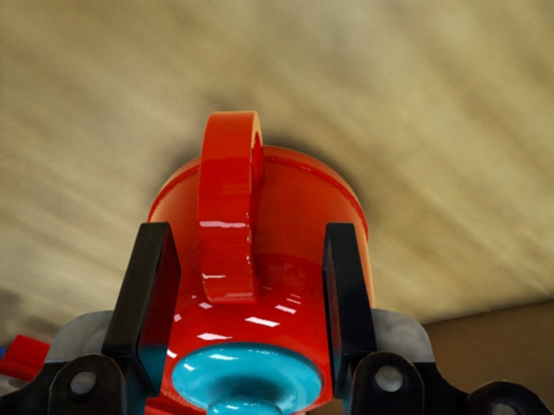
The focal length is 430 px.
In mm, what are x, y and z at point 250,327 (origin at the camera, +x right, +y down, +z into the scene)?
(-9, 39, 141)

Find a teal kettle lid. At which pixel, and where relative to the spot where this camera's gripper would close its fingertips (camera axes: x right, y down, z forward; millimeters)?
[246,392], offset (-4, 57, 36)

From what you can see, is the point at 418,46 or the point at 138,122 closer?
the point at 418,46

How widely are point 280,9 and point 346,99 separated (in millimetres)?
45

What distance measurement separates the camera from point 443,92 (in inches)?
6.91

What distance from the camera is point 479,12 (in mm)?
155

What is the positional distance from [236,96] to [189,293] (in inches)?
3.27

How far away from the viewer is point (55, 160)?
0.658 feet

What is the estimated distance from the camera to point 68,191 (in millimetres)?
213

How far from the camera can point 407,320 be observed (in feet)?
0.300

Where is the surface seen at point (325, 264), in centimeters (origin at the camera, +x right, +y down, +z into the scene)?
(1.4, 1.6, 12.2)

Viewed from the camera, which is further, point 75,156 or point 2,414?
point 75,156

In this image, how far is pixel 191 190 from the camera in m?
0.176

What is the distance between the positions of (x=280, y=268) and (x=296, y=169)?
52 mm

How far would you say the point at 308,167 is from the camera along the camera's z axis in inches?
7.22

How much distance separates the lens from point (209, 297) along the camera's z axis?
12.3 cm

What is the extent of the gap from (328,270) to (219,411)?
0.070m

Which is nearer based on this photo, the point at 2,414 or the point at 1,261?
the point at 2,414
